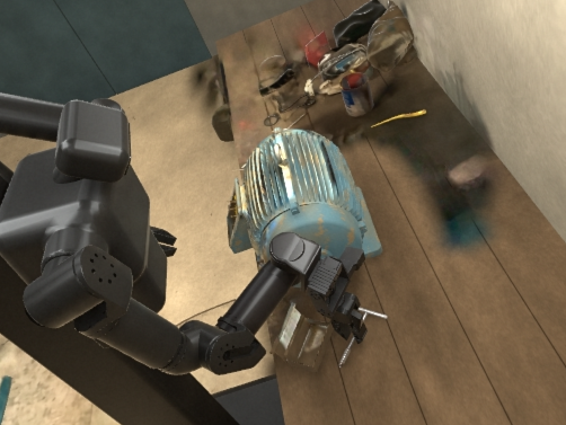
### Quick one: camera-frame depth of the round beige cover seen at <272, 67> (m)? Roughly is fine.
2.3

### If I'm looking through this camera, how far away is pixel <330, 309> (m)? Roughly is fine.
1.2

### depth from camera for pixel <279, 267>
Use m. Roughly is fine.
1.1

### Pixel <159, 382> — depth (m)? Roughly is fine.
1.4

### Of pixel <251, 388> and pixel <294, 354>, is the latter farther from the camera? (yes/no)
no

